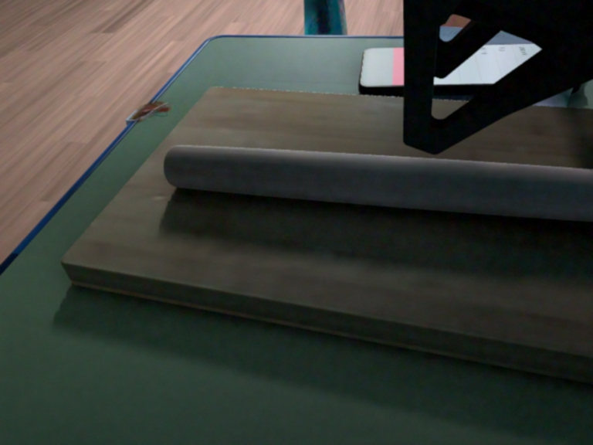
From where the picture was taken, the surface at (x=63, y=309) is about 0.273 m away.
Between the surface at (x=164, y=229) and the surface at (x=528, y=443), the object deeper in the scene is the surface at (x=164, y=229).
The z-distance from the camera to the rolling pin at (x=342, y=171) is 0.271 m.
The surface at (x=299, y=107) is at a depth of 0.373 m.
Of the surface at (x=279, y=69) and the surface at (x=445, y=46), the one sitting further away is the surface at (x=279, y=69).
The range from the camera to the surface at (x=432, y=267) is 0.247 m.
